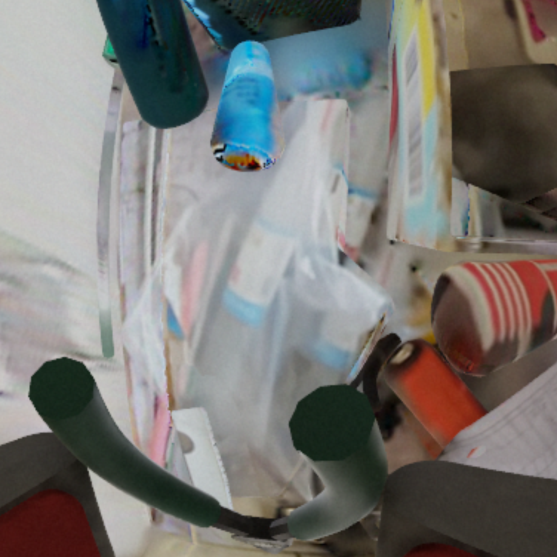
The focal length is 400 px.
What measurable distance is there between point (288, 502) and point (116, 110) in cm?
22.3

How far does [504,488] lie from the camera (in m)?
0.054

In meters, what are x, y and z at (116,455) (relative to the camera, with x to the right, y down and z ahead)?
(-0.031, 0.034, 0.067)

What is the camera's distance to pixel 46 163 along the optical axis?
5.17 inches

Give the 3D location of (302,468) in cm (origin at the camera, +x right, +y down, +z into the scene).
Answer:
(1.3, 10.1, 19.3)

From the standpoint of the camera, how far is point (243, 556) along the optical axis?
20.1cm

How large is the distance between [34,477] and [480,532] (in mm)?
78

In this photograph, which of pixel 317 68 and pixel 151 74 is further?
pixel 317 68

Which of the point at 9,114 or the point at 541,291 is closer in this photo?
the point at 9,114

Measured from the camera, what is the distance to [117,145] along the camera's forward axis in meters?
0.184

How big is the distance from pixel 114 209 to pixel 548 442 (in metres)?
0.259

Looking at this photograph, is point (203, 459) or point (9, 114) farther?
point (203, 459)

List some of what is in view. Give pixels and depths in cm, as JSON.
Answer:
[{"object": "pliers", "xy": [328, 439], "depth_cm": 4.5}]

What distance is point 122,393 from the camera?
0.194 m

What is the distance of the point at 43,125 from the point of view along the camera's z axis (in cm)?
12.6

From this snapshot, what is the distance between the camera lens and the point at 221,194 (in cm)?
17.3

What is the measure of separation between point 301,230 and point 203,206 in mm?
46

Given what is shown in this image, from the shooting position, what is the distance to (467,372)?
150 millimetres
